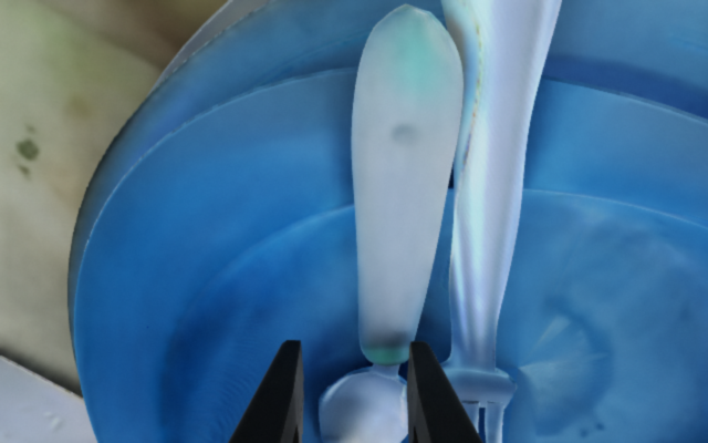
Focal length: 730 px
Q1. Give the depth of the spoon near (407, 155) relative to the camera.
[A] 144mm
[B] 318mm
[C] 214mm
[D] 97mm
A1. [D] 97mm

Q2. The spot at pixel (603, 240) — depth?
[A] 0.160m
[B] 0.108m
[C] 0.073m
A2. [A] 0.160m

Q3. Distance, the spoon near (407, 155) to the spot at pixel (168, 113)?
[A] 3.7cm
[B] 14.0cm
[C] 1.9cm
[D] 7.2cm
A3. [D] 7.2cm

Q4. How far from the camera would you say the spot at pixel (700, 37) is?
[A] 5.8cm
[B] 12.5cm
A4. [B] 12.5cm

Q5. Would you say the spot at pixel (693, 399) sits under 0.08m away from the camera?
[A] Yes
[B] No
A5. [B] No

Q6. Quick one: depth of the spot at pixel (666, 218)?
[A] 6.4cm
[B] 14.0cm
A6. [B] 14.0cm

